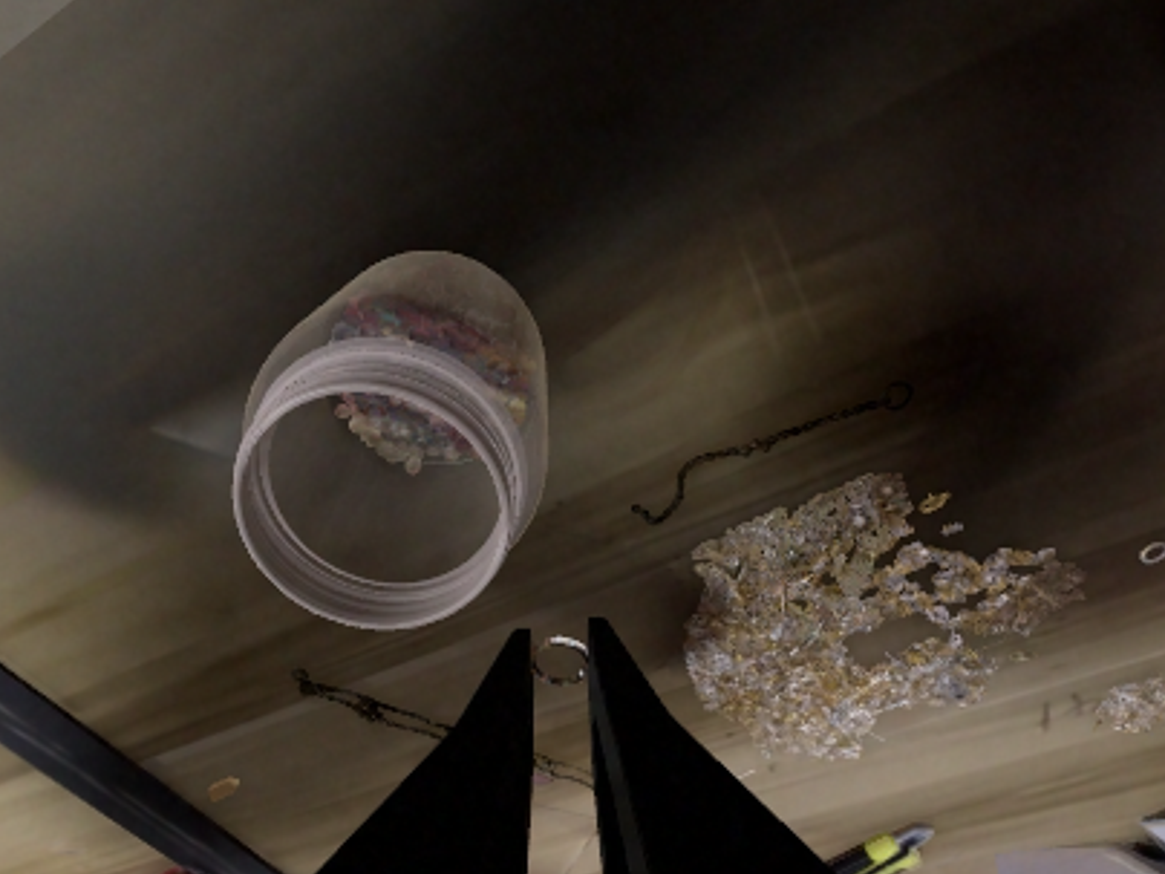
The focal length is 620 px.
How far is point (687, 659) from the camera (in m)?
0.317
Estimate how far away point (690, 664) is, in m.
0.320
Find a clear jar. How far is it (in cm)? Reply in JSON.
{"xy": [405, 549], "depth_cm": 20.1}
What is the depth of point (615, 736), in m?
0.070
